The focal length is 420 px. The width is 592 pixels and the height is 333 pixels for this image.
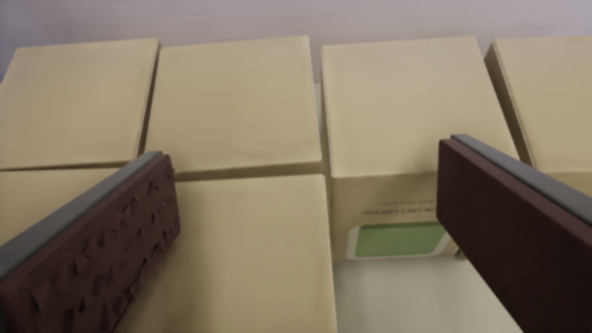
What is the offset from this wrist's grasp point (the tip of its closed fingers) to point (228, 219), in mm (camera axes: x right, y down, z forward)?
(-19, 9, 6)

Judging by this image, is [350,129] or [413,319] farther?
[413,319]

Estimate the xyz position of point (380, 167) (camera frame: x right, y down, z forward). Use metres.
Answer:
(0.022, 0.000, 0.109)

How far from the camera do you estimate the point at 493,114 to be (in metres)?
0.116

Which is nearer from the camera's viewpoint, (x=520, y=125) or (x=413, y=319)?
(x=520, y=125)

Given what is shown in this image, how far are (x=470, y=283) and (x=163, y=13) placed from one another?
0.169 metres

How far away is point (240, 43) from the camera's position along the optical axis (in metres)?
0.137

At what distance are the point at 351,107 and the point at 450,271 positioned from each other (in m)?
0.084

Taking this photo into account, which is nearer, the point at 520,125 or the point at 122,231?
the point at 122,231

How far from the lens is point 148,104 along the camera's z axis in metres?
0.127

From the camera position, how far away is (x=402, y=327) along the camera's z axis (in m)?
0.153

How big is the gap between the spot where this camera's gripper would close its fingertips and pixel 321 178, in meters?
0.011

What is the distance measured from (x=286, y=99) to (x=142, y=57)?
0.051 meters

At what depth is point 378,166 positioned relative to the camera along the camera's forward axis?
10.9 cm

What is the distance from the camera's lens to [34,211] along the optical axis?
0.355ft

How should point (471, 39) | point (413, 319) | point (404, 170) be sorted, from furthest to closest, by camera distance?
point (413, 319), point (471, 39), point (404, 170)

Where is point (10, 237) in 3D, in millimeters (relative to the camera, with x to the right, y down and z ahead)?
(-71, 18, 105)

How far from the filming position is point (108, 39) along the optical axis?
0.199 m

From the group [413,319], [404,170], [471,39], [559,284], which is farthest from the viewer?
[413,319]

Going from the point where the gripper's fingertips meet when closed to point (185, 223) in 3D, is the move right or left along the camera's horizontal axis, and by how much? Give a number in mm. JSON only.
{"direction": "left", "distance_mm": 30}

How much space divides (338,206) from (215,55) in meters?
0.062

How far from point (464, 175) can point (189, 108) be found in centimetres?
7.9

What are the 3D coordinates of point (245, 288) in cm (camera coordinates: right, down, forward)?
(-1.1, 2.7, 9.5)

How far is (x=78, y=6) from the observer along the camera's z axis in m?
0.184

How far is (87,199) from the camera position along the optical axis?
6.7 cm

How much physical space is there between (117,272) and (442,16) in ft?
0.537

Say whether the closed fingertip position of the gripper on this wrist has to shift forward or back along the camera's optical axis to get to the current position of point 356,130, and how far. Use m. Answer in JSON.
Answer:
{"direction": "forward", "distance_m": 0.018}
